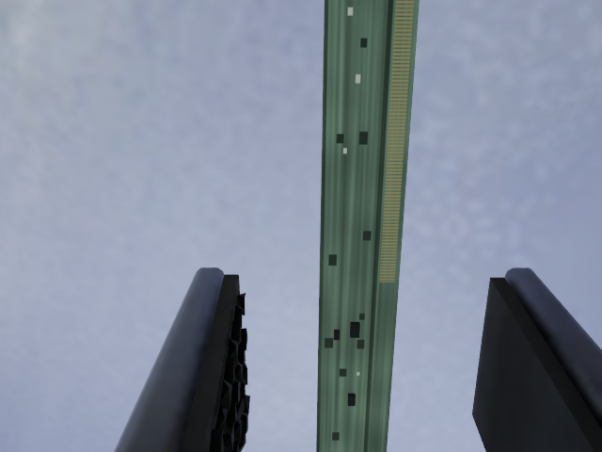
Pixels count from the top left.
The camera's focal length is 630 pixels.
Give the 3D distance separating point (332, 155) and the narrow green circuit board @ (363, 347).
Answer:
0.032 meters.
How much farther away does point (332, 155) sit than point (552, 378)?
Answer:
0.021 meters.
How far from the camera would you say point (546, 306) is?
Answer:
0.078 meters.
